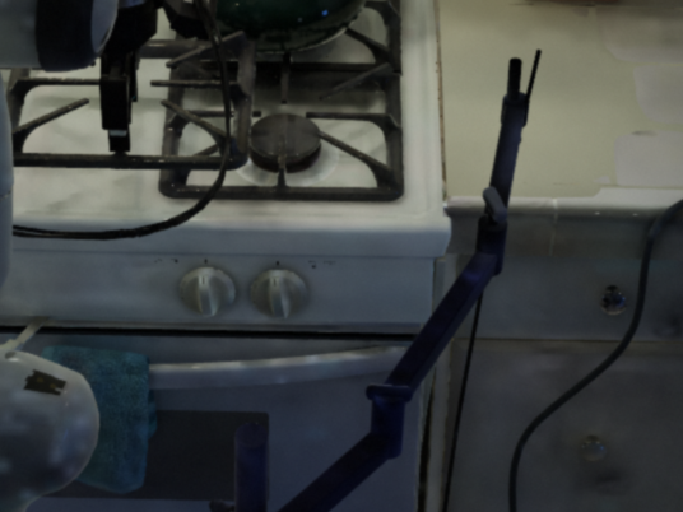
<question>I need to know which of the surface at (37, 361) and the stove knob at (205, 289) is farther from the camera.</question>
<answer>The stove knob at (205, 289).</answer>
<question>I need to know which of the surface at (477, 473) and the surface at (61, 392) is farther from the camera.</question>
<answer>The surface at (477, 473).</answer>
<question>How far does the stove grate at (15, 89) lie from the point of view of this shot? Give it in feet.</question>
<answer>7.6 feet.</answer>
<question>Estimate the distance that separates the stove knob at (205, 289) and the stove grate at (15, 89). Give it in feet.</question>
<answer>1.0 feet.</answer>
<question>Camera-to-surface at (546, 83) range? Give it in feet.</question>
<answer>8.1 feet.</answer>
